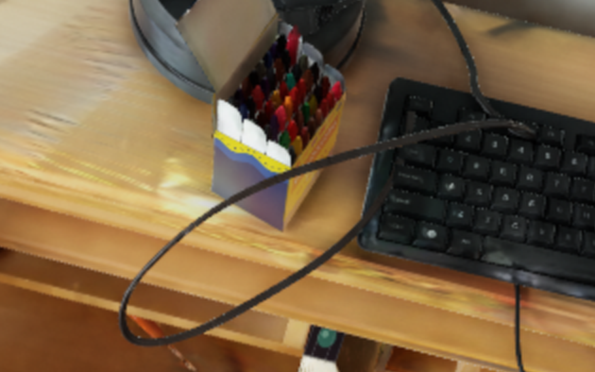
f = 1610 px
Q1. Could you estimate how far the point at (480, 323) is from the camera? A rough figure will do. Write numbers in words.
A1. One hundred twelve centimetres.

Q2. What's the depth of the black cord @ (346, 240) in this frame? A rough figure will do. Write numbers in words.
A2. One hundred seven centimetres.

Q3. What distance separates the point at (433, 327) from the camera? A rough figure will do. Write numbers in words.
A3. One hundred twelve centimetres.

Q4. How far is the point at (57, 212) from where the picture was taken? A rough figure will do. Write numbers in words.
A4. One hundred twelve centimetres.

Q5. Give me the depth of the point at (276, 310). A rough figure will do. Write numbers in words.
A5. One hundred twelve centimetres.

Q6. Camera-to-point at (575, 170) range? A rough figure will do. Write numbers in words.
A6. One hundred ten centimetres.

